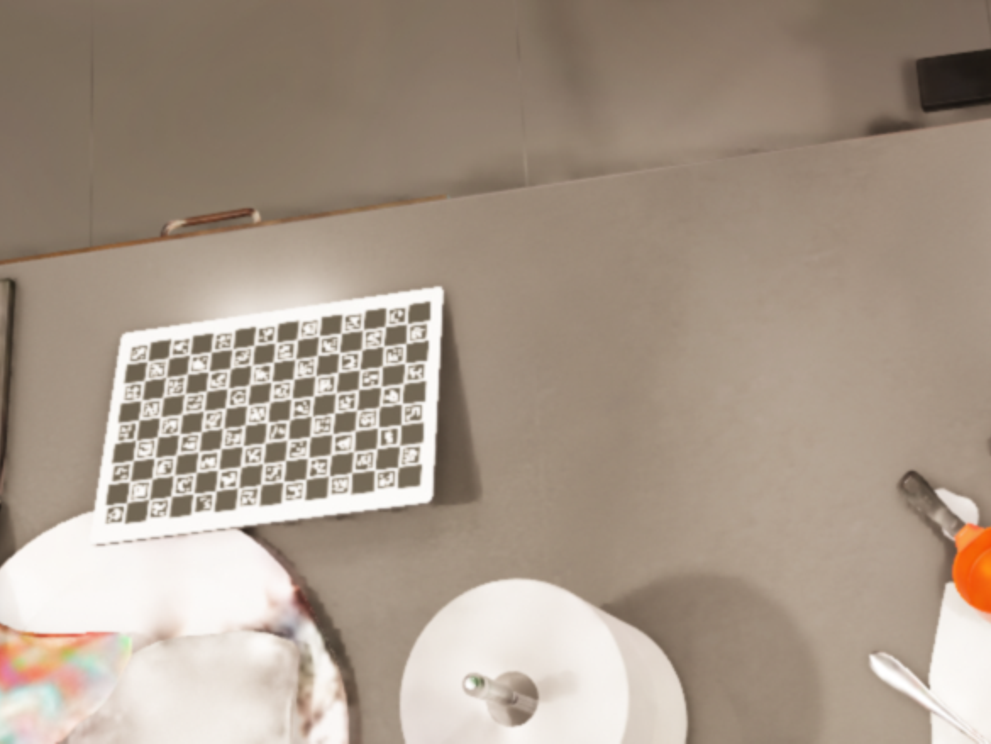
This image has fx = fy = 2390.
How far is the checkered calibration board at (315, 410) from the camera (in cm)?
212.7
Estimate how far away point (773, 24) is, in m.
3.062
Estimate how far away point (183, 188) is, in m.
3.204
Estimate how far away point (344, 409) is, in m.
2.010
